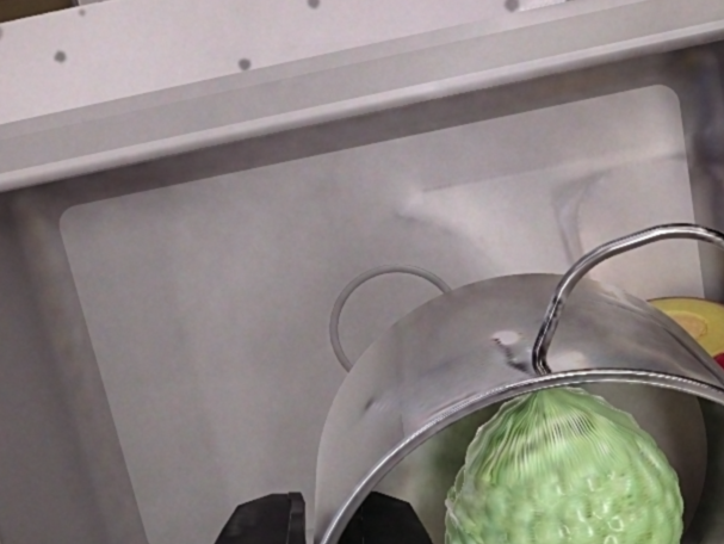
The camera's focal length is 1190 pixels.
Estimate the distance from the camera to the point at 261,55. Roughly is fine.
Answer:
28 centimetres
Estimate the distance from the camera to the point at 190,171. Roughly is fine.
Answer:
35 centimetres
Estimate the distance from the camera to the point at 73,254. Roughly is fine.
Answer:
35 centimetres
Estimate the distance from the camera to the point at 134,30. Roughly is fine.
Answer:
27 centimetres
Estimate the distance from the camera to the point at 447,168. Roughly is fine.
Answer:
35 centimetres
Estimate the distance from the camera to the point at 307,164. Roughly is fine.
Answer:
35 centimetres
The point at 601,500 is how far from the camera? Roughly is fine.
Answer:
21 centimetres
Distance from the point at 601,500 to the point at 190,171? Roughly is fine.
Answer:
18 centimetres
